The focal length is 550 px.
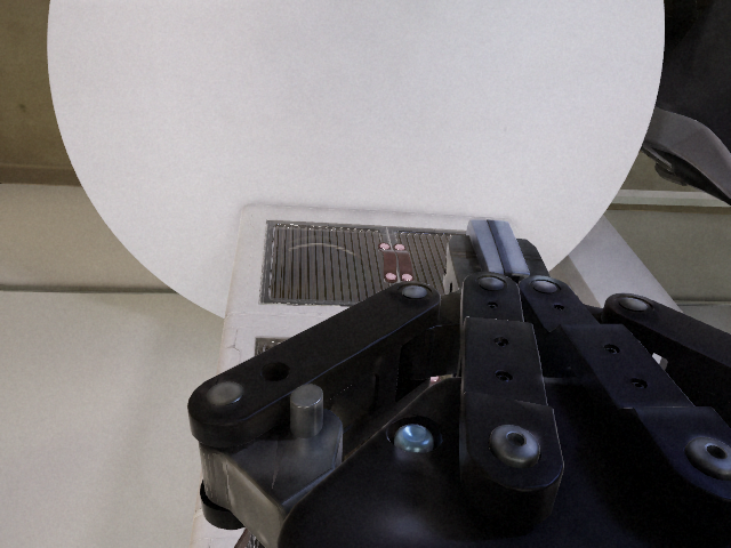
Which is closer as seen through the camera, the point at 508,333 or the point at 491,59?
the point at 508,333

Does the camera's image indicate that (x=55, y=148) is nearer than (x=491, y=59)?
No

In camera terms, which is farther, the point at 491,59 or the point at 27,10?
the point at 27,10

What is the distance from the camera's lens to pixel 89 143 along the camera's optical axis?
32.55 inches

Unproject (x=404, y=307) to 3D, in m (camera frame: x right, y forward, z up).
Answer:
(0.008, 0.113, -0.007)

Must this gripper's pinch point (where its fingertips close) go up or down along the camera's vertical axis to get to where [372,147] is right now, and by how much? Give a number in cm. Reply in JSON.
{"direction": "up", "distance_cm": 19.3}

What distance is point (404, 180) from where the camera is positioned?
3.003ft

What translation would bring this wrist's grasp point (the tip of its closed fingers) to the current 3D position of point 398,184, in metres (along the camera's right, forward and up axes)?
(0.019, 0.749, 0.143)

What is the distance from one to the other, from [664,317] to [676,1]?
60.58 inches

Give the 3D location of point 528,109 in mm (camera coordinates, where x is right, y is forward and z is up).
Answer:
(253, 858, 257)

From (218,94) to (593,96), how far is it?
56.9 centimetres

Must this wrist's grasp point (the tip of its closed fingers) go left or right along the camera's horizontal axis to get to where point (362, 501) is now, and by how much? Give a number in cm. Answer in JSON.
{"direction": "left", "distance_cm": 3.6}

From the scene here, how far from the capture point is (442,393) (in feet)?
0.30

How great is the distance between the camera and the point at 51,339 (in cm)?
106.5

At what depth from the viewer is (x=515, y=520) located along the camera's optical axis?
0.221 feet

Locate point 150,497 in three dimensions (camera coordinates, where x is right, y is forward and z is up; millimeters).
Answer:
(-326, 834, -338)

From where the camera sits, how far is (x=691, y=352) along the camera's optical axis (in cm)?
10.4

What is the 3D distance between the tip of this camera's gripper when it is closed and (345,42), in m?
0.68

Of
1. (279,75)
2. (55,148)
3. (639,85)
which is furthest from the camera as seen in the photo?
(55,148)

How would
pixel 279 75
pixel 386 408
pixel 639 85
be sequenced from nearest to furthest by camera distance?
pixel 386 408 < pixel 279 75 < pixel 639 85

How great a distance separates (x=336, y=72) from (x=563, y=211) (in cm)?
47.3

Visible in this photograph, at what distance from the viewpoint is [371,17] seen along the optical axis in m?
0.76

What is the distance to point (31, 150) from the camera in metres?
1.57

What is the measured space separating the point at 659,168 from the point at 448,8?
82.5 cm

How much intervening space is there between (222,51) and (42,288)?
0.72 meters

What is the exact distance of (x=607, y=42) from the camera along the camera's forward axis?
0.81 metres

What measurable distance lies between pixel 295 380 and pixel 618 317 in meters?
0.07
